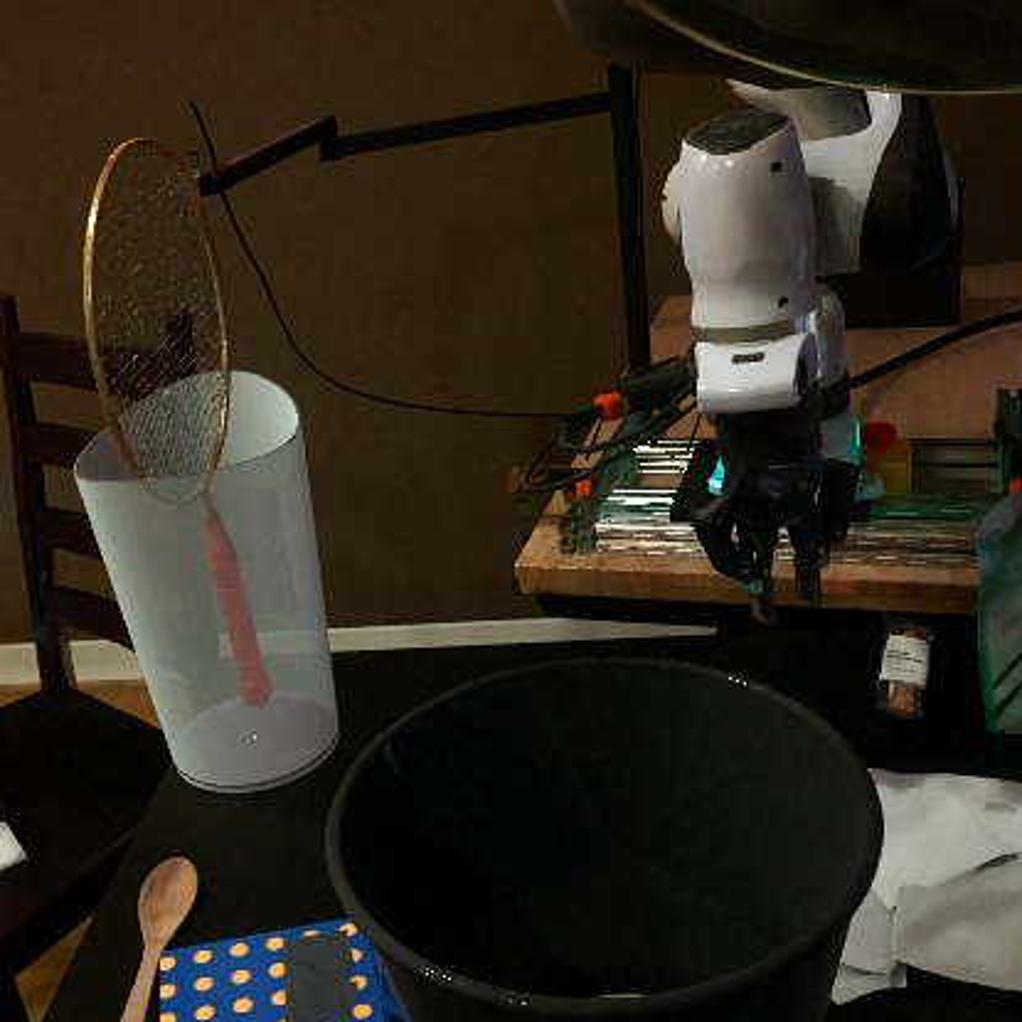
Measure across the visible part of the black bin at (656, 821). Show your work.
Actual size ≈ 26.4 cm
Edge pixels: (328, 860), (879, 860)
Size in the image = 879 - 328 = 551 px
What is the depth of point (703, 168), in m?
0.86
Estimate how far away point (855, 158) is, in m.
0.91
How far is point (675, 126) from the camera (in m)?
2.26
